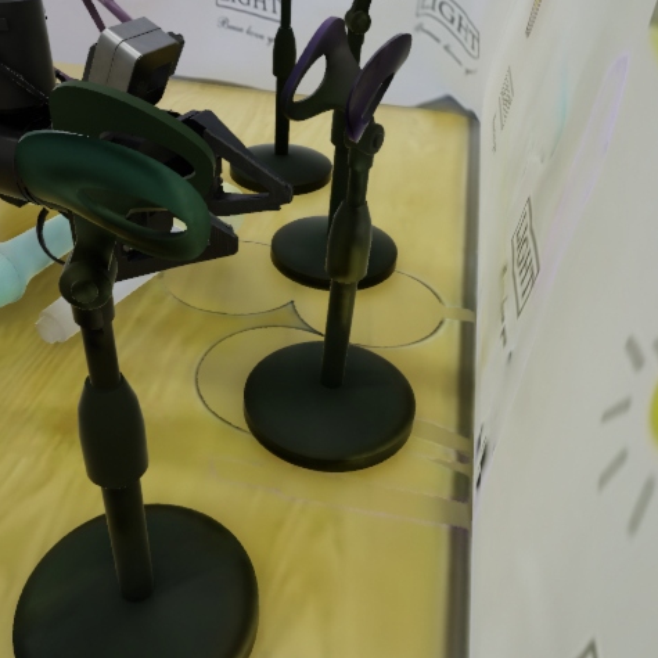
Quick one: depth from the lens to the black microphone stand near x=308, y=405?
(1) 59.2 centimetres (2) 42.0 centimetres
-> (2) 42.0 centimetres
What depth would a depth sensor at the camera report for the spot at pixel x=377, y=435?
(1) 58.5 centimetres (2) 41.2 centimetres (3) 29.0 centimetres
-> (2) 41.2 centimetres
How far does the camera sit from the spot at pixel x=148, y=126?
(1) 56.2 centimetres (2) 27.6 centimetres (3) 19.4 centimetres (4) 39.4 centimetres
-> (3) 19.4 centimetres
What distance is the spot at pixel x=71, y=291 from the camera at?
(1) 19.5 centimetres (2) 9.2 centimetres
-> (1) 19.5 centimetres
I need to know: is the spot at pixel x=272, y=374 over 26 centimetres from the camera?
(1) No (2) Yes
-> (2) Yes
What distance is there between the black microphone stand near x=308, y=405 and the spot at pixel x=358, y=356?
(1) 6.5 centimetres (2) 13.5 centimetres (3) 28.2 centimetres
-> (1) 6.5 centimetres
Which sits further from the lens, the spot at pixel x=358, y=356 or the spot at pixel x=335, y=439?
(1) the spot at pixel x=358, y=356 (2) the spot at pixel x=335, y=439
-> (1) the spot at pixel x=358, y=356
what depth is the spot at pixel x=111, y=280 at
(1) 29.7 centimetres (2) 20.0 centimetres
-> (2) 20.0 centimetres
